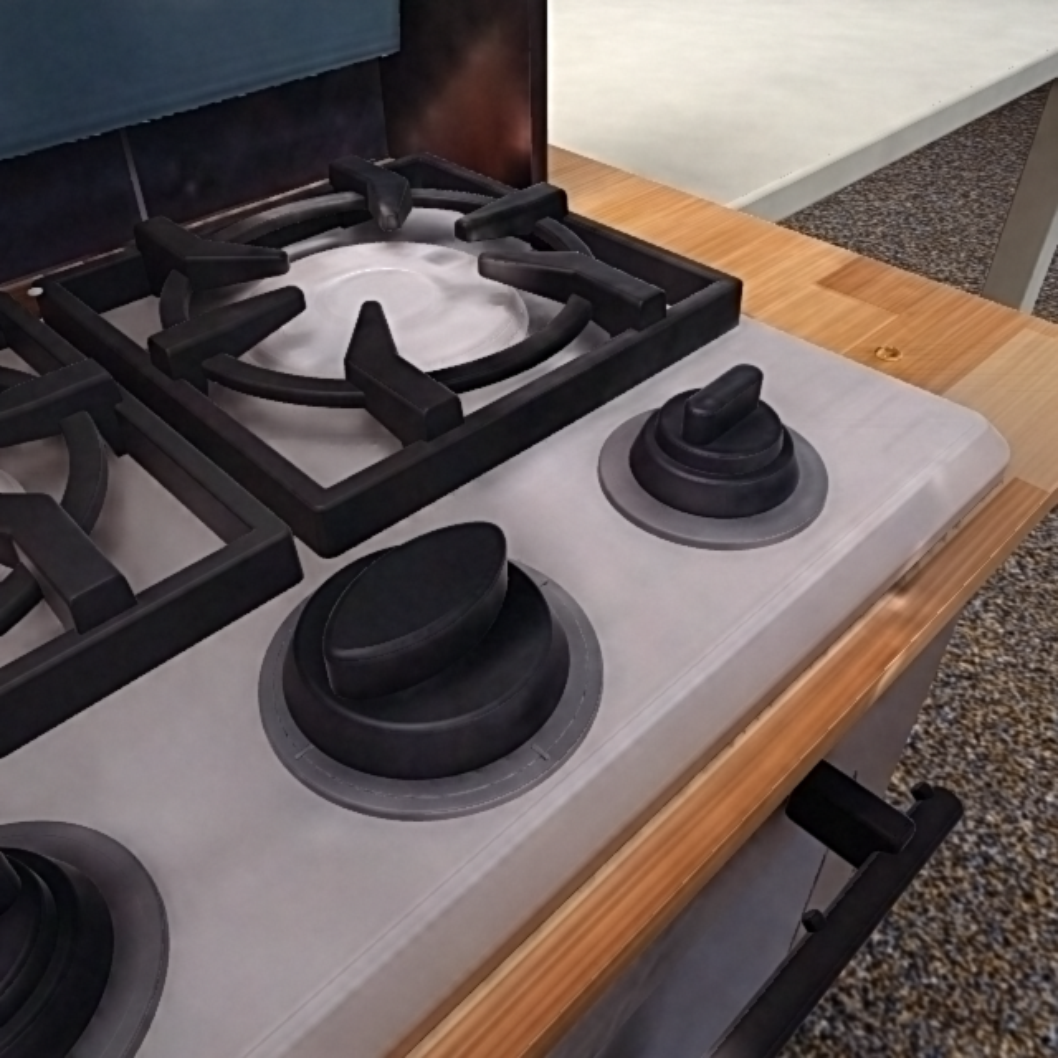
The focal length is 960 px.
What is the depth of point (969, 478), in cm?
21.3
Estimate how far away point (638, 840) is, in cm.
15.6
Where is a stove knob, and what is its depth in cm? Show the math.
Pixel: (387, 635)
Endpoints: (296, 725), (546, 600)
Apparent size = √((546 − 296)² + (725 − 600)²) = 280 px
Actual size ≈ 4.6 cm
Distance = focal length × actual size / apparent size = 960 × 4.6 / 280 = 15.8 cm
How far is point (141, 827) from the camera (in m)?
0.145
